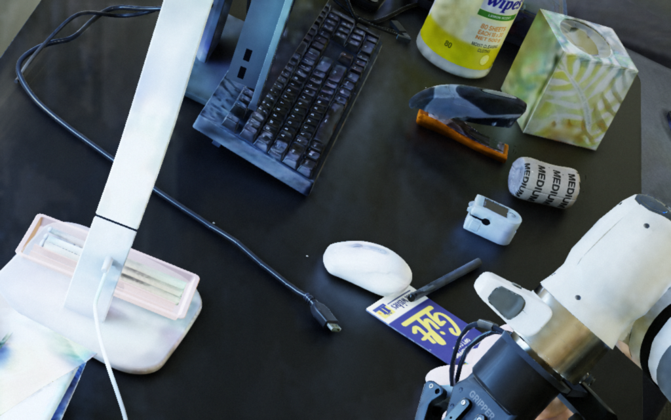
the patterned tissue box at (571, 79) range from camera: 2.55m.
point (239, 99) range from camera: 2.26m.
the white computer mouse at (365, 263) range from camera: 2.09m.
